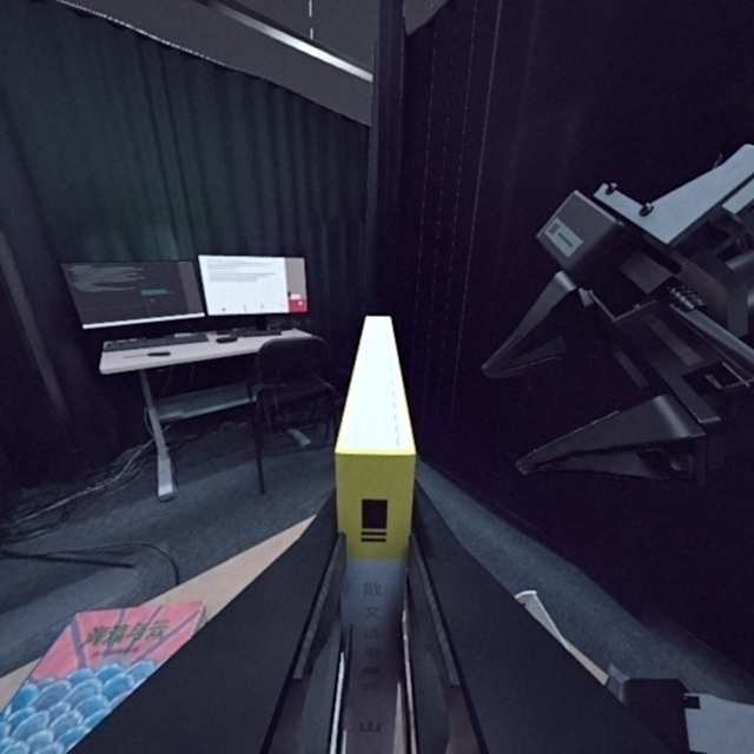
**Question:** Need the left-right offset of point <620, 265> wrt the fingertips. Roughly is fine.
**Answer:** 9 centimeters to the right.

**Question:** Does reaching point <628, 438> mean moving the hand left or right?
**Answer:** Right.

**Question:** Is it a move to the right to line the TCP up with point <696, 232>?
**Answer:** Yep.

